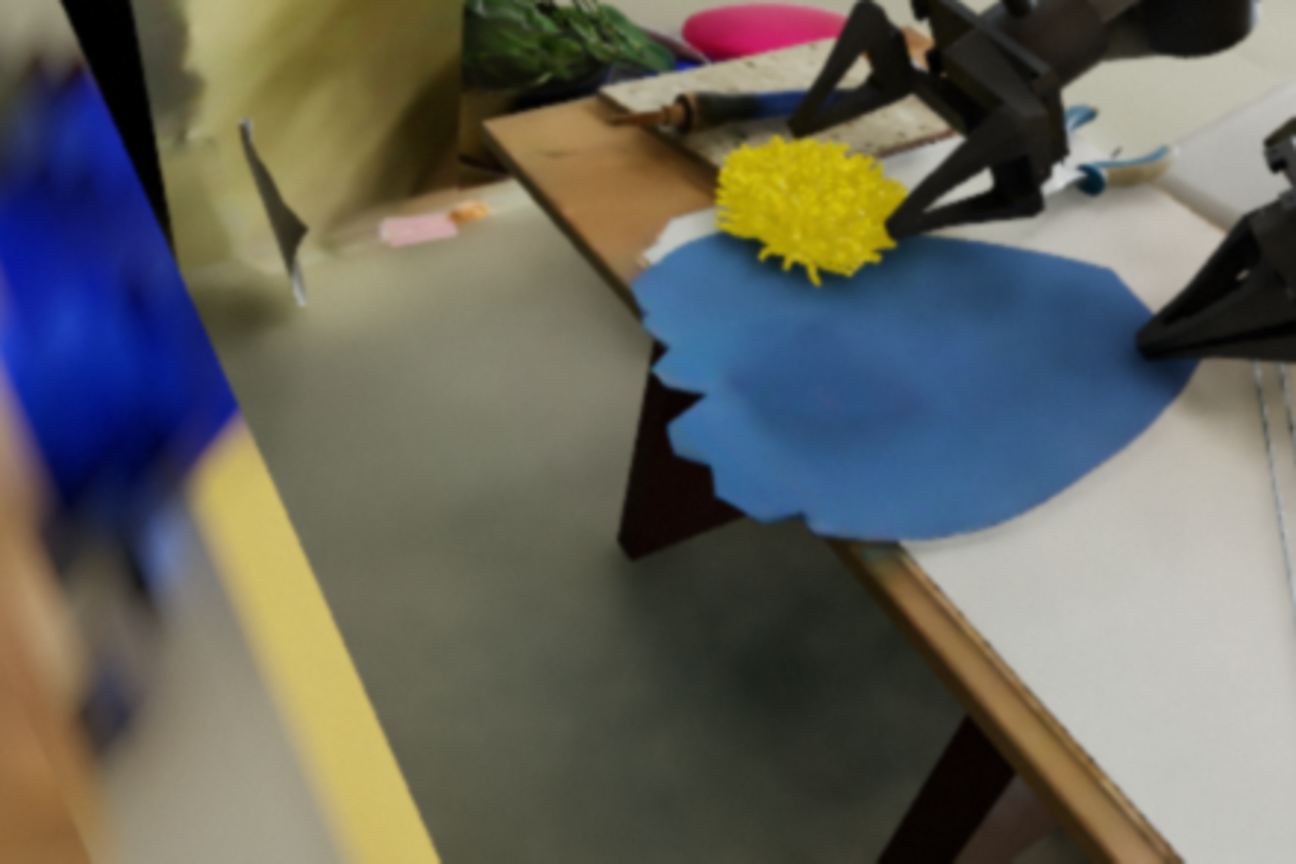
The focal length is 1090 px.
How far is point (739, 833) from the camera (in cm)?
63.4
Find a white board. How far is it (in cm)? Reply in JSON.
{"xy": [1171, 715], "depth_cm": 38.0}
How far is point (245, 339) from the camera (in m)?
0.890
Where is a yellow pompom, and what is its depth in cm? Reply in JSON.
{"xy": [786, 186], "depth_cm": 54.8}
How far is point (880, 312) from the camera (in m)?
0.527
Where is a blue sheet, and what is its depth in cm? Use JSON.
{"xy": [900, 451], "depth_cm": 45.8}
